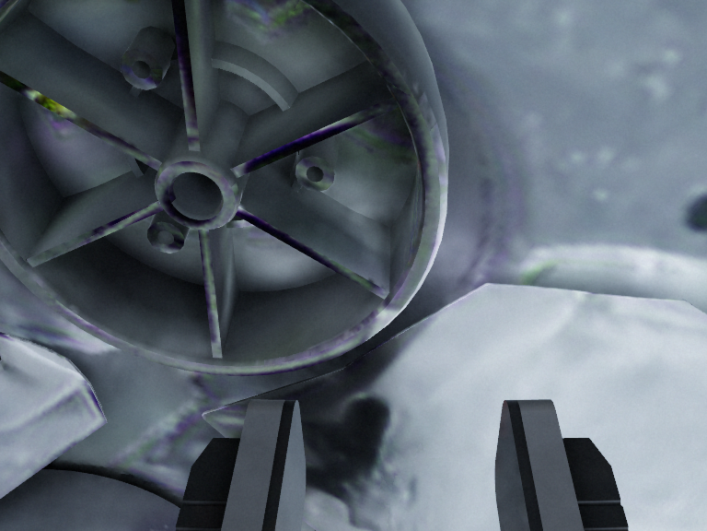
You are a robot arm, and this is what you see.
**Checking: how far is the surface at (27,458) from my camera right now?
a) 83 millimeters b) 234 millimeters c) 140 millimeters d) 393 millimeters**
b

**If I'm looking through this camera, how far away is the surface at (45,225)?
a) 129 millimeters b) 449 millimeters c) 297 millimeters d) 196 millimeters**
d

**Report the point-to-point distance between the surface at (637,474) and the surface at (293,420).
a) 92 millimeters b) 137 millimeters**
b

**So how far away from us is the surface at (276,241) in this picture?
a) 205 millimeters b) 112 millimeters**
a

